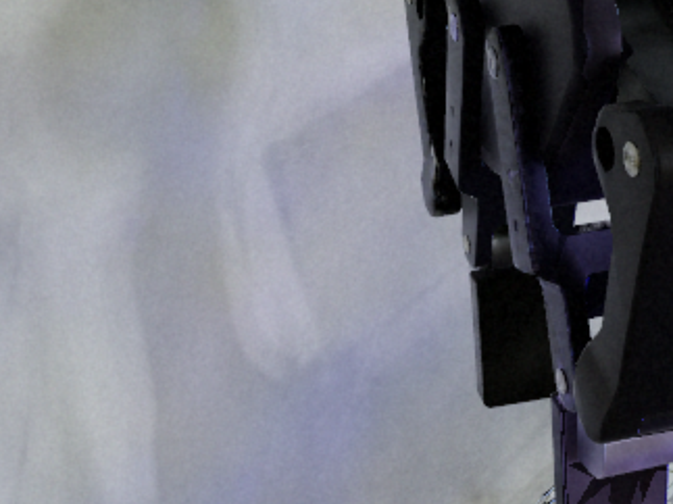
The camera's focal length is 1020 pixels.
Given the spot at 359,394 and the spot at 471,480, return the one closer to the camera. the spot at 359,394
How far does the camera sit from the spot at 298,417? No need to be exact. 41 inches
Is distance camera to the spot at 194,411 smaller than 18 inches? nope
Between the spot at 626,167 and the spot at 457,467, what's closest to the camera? the spot at 626,167
